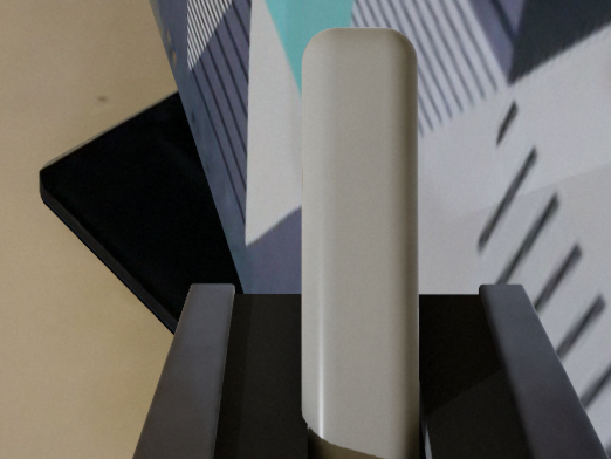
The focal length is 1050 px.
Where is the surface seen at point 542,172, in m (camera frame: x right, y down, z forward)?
(0.079, -0.019, 0.353)

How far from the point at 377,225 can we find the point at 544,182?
27.6 centimetres

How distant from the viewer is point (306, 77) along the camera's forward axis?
0.090 m

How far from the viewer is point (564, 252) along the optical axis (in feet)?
1.137

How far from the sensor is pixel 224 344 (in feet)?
0.317

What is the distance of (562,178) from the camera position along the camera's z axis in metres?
0.343

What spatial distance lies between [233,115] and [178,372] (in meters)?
0.589

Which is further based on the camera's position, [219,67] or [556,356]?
[219,67]

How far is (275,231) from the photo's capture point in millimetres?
624

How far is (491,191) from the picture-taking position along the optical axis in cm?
38.6

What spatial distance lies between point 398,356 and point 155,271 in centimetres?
70.8

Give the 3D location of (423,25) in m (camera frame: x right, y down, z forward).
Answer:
(0.047, -0.081, 0.421)

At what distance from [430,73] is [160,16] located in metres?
0.443

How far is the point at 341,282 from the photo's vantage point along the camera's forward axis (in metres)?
0.087

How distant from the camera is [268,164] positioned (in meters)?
0.621

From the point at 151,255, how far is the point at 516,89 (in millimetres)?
473

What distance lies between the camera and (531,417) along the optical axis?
8.6 cm

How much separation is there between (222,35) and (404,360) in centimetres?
60.5

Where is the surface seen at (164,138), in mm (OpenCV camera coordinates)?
(-115, -73, 859)
